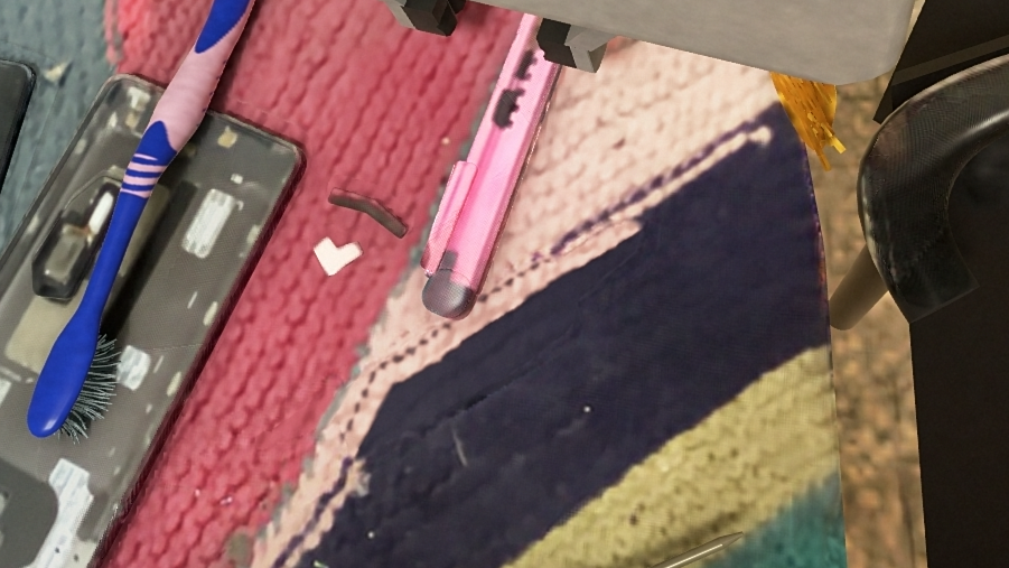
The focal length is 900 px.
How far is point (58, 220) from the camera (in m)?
0.281
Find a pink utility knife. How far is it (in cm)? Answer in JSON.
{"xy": [465, 222], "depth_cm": 25.9}
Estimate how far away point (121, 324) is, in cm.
26.9
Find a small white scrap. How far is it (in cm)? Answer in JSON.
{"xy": [347, 252], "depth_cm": 26.8}
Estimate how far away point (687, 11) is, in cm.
17.3
